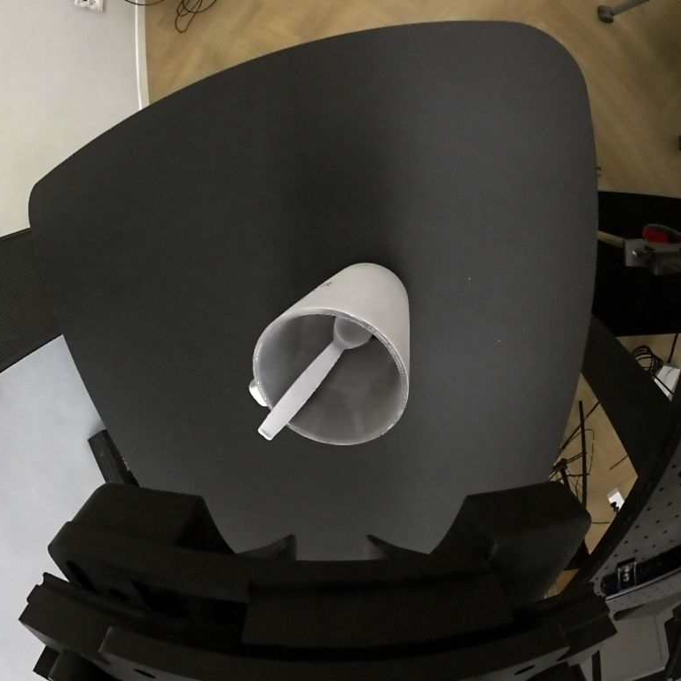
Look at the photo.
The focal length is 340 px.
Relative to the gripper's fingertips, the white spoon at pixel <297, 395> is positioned 20 mm left, 38 mm up and 80 mm forward.
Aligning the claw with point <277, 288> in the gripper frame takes 48 mm left and 84 mm up.
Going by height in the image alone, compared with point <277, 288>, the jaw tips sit lower.
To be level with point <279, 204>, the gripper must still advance 185 mm.
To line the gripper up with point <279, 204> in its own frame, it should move 42 mm left and 159 mm up.
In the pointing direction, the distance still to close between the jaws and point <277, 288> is 199 mm.
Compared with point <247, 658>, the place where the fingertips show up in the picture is higher.
